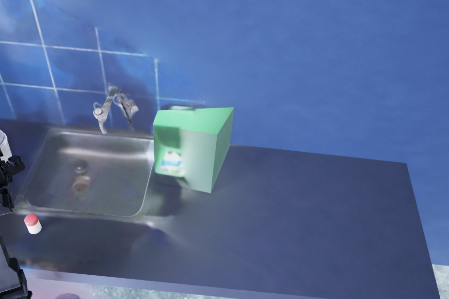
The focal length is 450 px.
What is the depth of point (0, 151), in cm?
147.3
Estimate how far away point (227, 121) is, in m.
1.682
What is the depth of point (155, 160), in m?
1.662
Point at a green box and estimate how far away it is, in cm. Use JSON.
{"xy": [176, 141], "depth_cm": 162.4}
